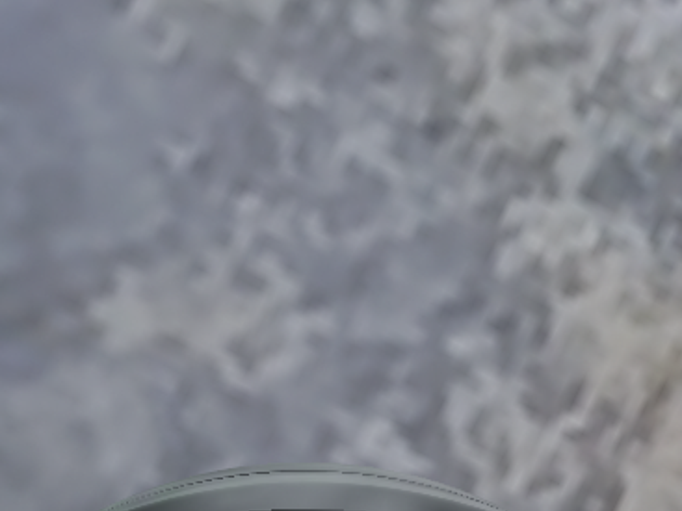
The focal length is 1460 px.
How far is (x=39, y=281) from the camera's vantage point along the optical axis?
223 millimetres

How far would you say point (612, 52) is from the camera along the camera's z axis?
0.244 m

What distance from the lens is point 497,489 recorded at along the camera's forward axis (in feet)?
0.801

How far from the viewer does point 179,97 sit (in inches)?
8.92

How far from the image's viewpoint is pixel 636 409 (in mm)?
249

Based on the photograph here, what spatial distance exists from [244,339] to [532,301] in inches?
1.93

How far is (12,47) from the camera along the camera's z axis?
22.0 centimetres

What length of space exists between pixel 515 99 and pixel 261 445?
70mm

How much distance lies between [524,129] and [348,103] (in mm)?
30

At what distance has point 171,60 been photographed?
0.226 meters

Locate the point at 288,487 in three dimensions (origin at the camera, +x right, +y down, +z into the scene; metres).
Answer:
(-0.003, 0.013, 0.082)

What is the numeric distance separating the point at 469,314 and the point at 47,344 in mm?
68

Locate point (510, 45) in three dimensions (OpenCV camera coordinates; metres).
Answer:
(0.028, -0.035, 0.239)

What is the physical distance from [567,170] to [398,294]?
0.036m

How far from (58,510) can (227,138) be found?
6.3cm

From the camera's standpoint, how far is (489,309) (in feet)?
0.793

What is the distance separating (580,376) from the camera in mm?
246

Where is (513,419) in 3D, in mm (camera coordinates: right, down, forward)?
(29, 27, 244)
